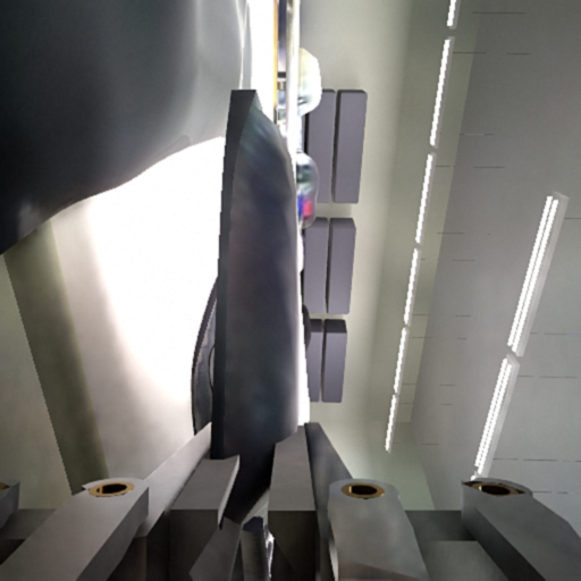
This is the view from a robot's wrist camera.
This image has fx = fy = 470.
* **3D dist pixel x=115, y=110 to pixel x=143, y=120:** 27 mm
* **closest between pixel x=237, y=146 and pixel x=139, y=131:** pixel x=237, y=146
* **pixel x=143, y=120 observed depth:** 201 mm
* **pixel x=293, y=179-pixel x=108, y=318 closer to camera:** pixel x=293, y=179
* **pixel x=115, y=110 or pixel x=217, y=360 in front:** pixel x=217, y=360
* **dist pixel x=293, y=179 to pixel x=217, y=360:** 84 mm
